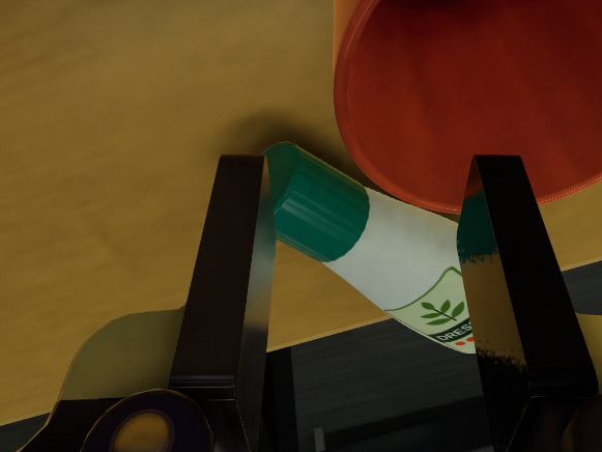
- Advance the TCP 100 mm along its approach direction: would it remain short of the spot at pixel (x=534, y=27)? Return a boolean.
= false
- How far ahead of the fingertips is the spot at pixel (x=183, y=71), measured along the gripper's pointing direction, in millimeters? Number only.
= 100
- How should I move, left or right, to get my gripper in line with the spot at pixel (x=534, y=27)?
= right
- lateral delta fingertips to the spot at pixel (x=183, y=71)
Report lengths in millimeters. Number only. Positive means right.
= -58
